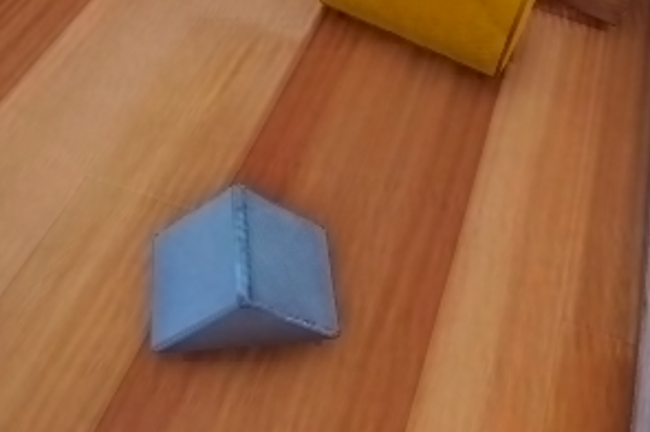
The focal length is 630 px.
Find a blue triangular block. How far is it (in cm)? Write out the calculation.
Pixel: (219, 265)
Edges: (152, 273), (330, 258)
Span in the image = sqrt((330 - 152)**2 + (273 - 258)**2) = 179 px
Physical span ~ 4.0 cm
Distance from the camera = focal length * physical span / span in the image = 630 * 4.0 / 179 = 14.1 cm
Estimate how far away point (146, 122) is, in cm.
16.3
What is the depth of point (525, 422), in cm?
14.0
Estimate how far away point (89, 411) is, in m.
0.125
